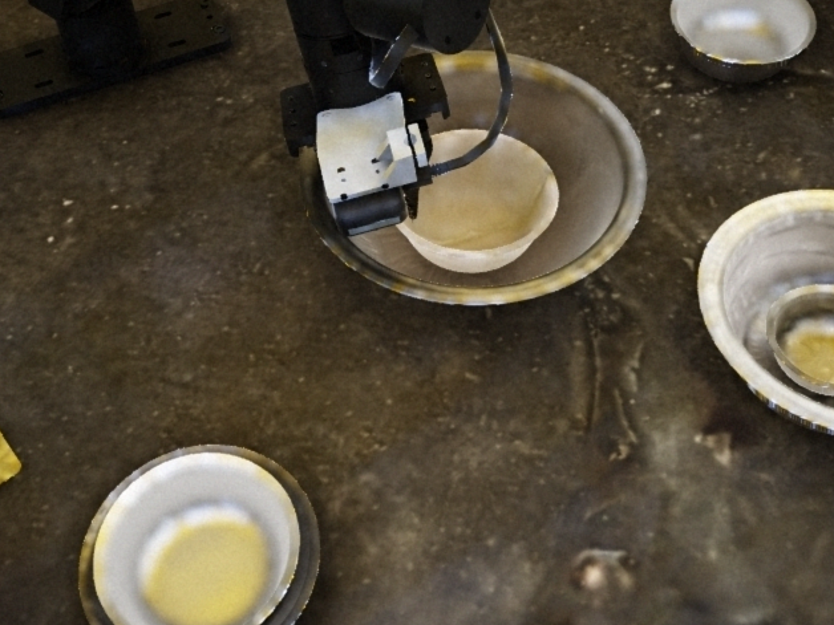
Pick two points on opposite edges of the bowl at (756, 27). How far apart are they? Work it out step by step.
Physical size ≈ 10.6 cm
Opposite edges: (674, 26), (816, 26)
Size in the image = 816 - 674 = 142 px
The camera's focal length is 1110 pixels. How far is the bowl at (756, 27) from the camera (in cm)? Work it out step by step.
Distance = focal length · physical size / size in the image = 1110 · 10.6 / 142 = 82.9 cm
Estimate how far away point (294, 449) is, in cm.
67.3
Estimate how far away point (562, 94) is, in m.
0.772
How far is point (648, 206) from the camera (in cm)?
78.7
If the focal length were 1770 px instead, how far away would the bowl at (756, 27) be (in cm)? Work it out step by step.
Distance = focal length · physical size / size in the image = 1770 · 10.6 / 142 = 132.1 cm
